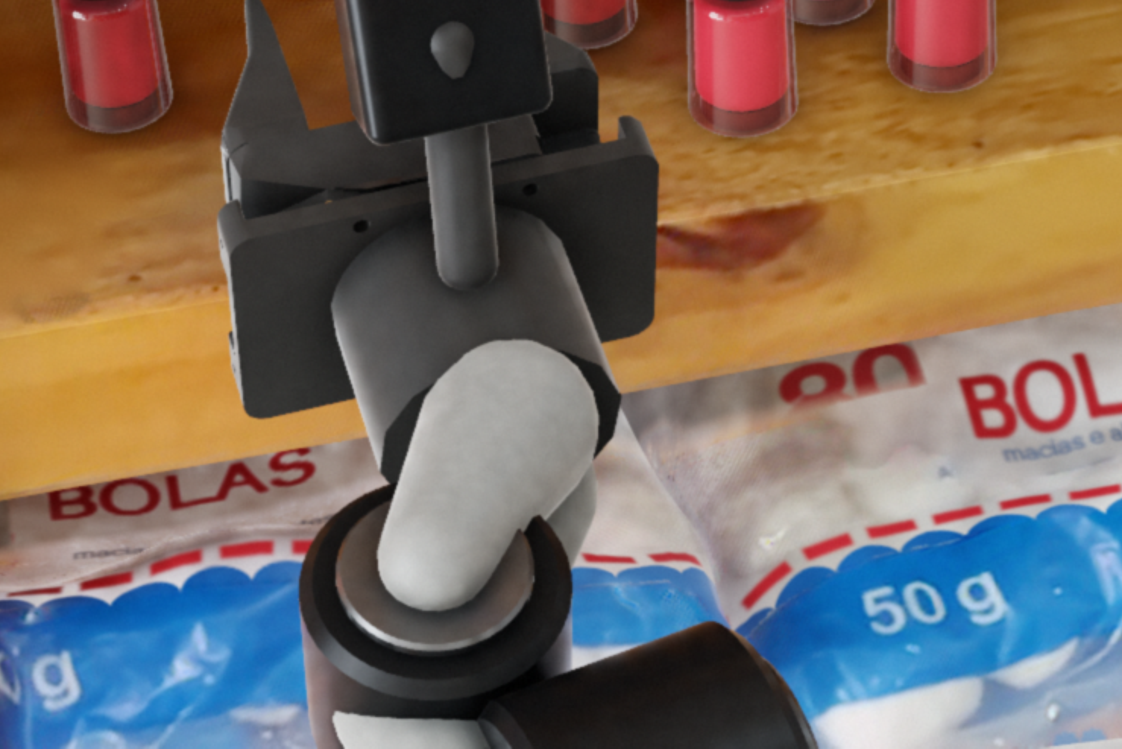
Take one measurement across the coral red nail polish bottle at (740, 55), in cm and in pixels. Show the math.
Real size ≈ 2.9 cm
Opposite edges: (687, 58), (795, 52)
Size in pixels = √((795 − 687)² + (58 − 52)²) = 108 px
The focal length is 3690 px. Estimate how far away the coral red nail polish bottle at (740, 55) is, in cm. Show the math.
Depth = focal length × real size ÷ size in pixels = 3690 × 2.9 ÷ 108 = 99.1 cm
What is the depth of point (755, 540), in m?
1.082
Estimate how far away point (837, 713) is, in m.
1.050
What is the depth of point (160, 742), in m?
1.020
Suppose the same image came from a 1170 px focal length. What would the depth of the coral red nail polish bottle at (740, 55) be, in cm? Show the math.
Depth = focal length × real size ÷ size in pixels = 1170 × 2.9 ÷ 108 = 31.4 cm
